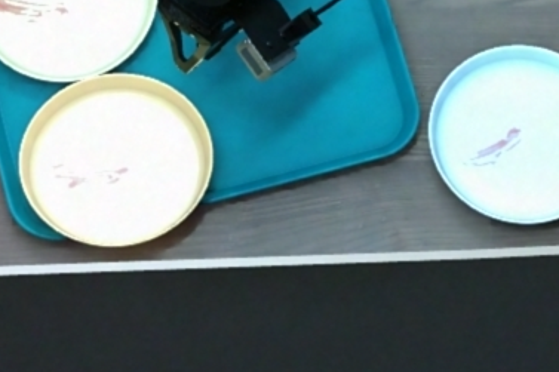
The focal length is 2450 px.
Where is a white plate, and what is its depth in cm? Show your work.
Location: (552, 117)
Endpoints: (522, 45), (522, 223)
Size in pixels = 223 - 45 = 178 px
True size: about 18.0 cm
Depth = focal length * true size / size in pixels = 2450 * 18.0 / 178 = 247.8 cm
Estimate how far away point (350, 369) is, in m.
1.605
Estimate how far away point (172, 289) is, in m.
1.404
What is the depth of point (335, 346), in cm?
154.5
